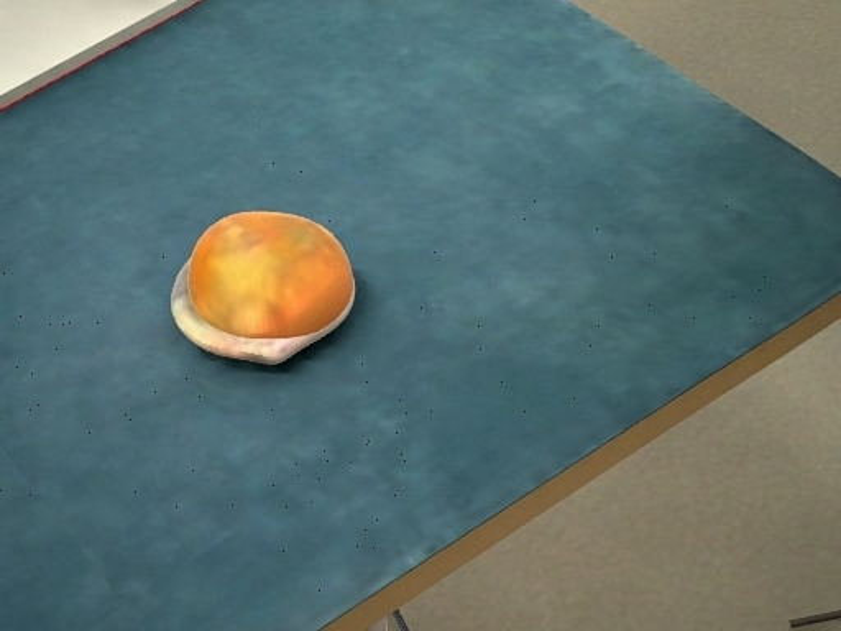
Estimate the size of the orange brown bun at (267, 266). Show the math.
True size: about 7.6 cm
Edge pixels: (251, 361), (277, 212)
Size in pixels = sqrt((277 - 251)^2 + (361 - 212)^2) = 151 px
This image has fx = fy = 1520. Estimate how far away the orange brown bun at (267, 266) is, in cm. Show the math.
Depth = focal length * true size / size in pixels = 1520 * 7.6 / 151 = 76.5 cm
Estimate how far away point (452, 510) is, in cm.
67.8
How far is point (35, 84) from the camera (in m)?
0.922
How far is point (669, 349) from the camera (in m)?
0.737
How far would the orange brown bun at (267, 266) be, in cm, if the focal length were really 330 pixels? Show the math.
Depth = focal length * true size / size in pixels = 330 * 7.6 / 151 = 16.6 cm
